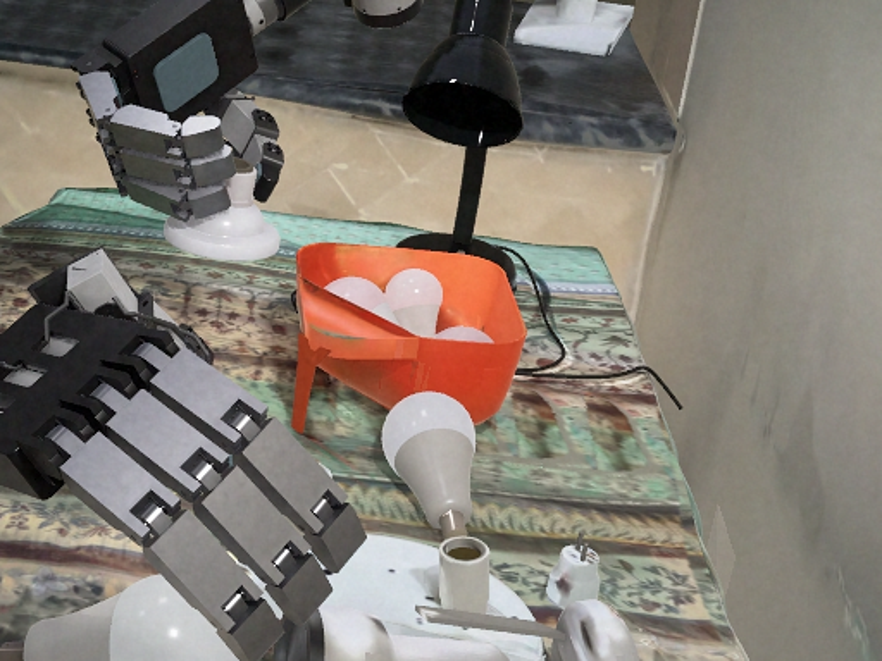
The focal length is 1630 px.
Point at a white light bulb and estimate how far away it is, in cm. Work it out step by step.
Position in the image: (445, 455)
Endpoints: (391, 466), (471, 466)
Apparent size = 471 - 391 = 80 px
True size ≈ 7.4 cm
Distance = focal length * true size / apparent size = 1630 * 7.4 / 80 = 150.8 cm
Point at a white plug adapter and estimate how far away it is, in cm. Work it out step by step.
Position in the image: (567, 589)
Endpoints: (551, 569), (597, 569)
Apparent size = 597 - 551 = 46 px
True size ≈ 4.0 cm
Distance = focal length * true size / apparent size = 1630 * 4.0 / 46 = 141.7 cm
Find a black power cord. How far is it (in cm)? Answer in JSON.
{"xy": [612, 376], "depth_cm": 176.5}
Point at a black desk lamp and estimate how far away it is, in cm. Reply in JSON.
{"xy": [465, 67], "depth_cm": 168.9}
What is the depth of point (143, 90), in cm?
133.3
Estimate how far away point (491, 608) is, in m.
1.291
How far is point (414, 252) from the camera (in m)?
1.701
